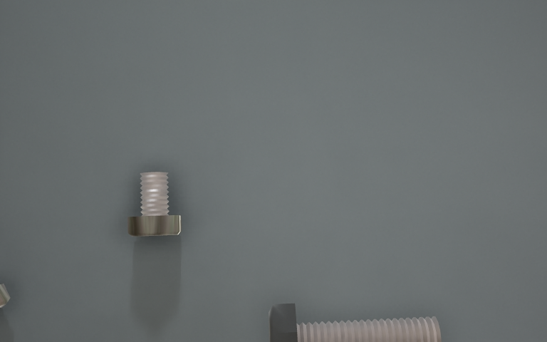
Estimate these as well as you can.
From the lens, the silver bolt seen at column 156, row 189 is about 12.9 cm away.
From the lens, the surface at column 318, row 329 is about 9.3 cm away.
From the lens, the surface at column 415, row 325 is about 9.3 cm away.
